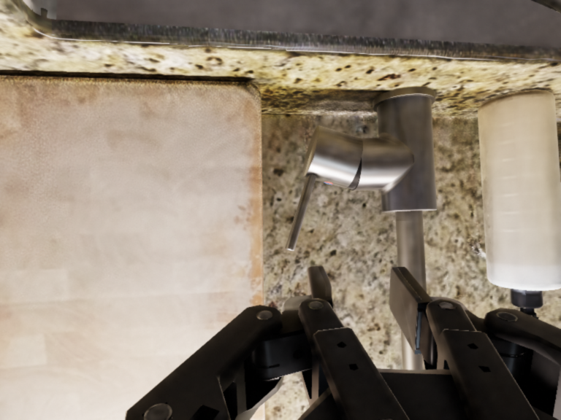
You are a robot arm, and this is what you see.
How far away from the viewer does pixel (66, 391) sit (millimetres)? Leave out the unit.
269
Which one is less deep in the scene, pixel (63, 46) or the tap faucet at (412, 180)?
pixel (63, 46)
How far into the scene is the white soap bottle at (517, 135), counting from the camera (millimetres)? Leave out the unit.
301
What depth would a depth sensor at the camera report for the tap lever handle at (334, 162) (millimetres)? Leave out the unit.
282
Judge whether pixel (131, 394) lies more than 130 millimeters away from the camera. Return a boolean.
True
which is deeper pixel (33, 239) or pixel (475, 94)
pixel (475, 94)
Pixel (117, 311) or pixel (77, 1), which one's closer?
pixel (77, 1)
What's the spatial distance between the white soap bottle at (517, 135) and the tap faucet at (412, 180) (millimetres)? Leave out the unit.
107
